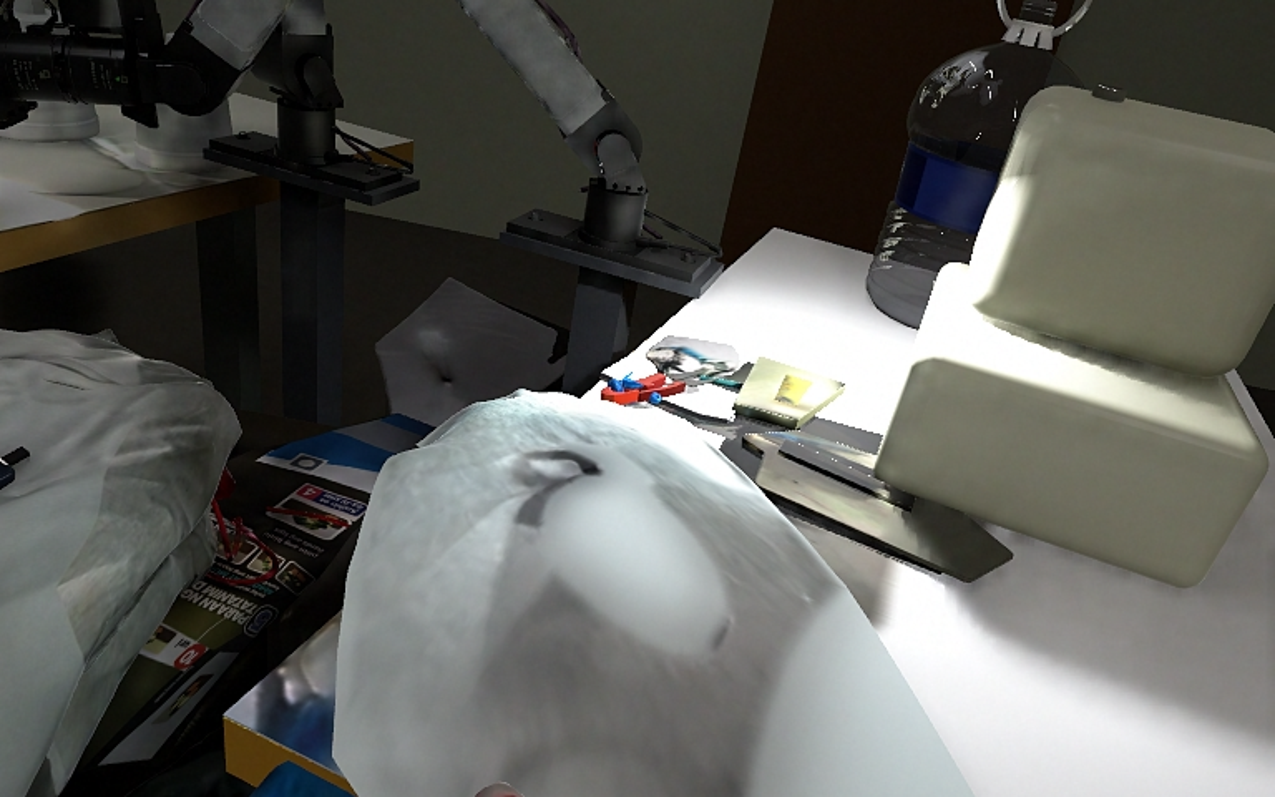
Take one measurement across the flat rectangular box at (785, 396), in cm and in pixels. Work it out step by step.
Real size: about 6.7 cm
Opposite edges: (744, 383), (823, 408)
Apparent size = sqrt((823 - 744)^2 + (408 - 383)^2) = 83 px
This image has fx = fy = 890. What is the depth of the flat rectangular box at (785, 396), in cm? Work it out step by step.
Distance = focal length * real size / apparent size = 890 * 6.7 / 83 = 71.8 cm
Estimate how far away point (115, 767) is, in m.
0.771
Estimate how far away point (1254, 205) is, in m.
0.561
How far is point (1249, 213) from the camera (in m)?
0.564
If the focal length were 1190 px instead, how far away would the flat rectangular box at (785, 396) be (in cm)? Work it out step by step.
Distance = focal length * real size / apparent size = 1190 * 6.7 / 83 = 96.1 cm
